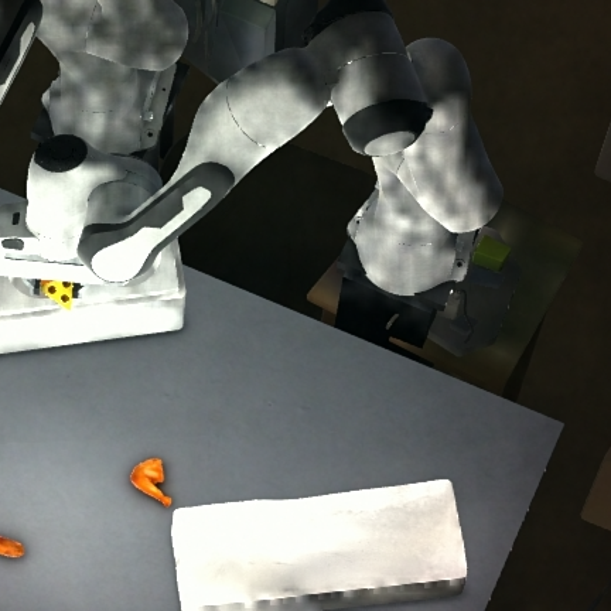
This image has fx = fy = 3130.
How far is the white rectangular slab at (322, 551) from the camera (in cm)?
435.8
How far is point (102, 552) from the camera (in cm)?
444.4
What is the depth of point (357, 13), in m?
3.99
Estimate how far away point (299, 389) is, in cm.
454.4
